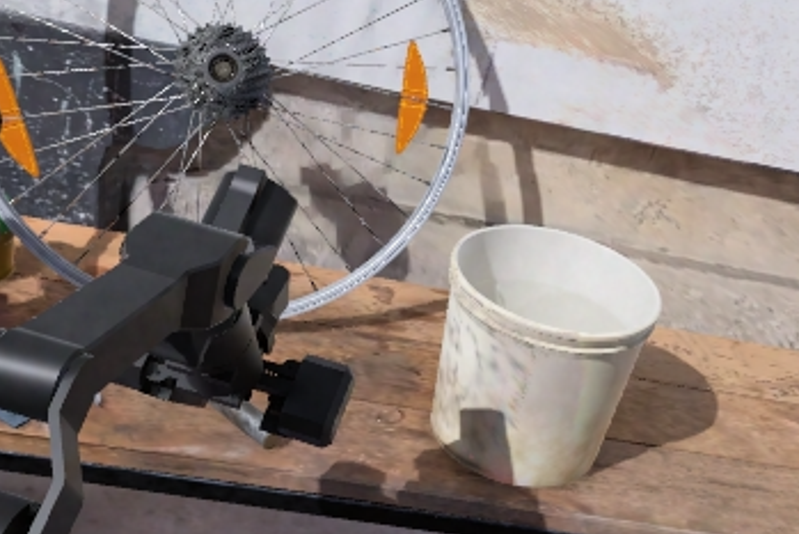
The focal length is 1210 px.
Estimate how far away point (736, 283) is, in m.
1.746
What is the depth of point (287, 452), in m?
1.234
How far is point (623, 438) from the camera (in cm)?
139.5
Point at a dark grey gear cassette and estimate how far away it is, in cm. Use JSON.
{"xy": [230, 44], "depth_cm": 132.2}
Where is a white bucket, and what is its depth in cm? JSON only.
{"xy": [509, 322], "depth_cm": 117.5}
